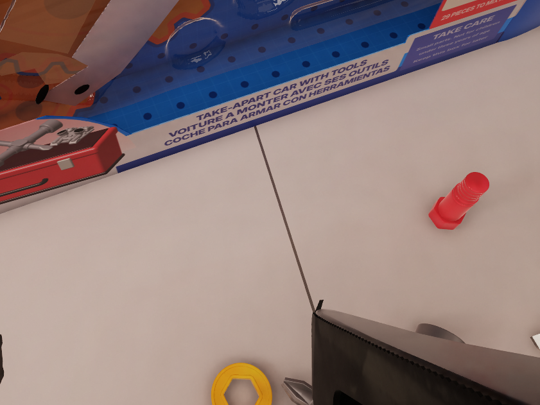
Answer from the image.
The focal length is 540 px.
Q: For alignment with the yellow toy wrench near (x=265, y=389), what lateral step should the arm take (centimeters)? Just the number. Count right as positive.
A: 4.1
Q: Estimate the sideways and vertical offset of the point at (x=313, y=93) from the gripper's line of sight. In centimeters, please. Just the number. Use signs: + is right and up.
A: [8.3, 3.2]
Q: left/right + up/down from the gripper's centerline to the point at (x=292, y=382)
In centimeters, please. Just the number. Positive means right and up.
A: [5.4, -11.6]
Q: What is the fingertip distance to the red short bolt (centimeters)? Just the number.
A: 26.5
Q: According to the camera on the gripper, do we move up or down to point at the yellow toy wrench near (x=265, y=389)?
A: down
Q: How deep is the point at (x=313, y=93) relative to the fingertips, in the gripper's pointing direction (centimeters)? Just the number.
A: 29.0
